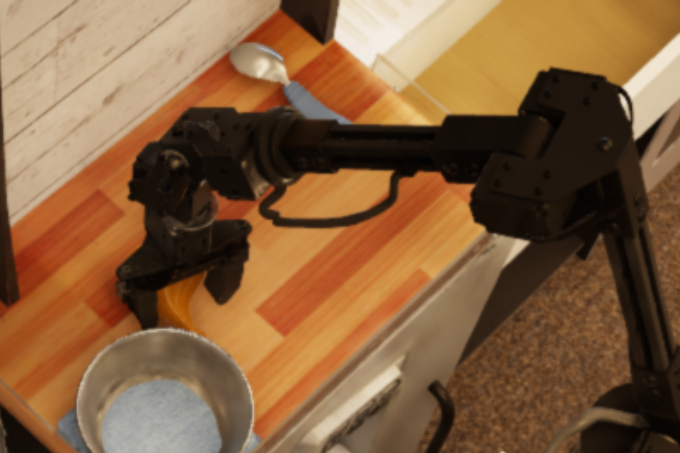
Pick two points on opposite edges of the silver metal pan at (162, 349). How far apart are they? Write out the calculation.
Real size ≈ 11.8 cm
Edges: (87, 449), (242, 371)
Apparent size = sqrt((242 - 87)^2 + (449 - 371)^2) = 174 px
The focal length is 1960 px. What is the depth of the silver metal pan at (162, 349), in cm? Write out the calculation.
Depth = focal length * real size / apparent size = 1960 * 11.8 / 174 = 132.9 cm
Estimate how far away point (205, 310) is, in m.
1.391
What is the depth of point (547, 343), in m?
2.032
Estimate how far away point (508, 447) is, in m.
1.967
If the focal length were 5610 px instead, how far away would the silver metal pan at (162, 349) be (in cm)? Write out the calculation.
Depth = focal length * real size / apparent size = 5610 * 11.8 / 174 = 380.4 cm
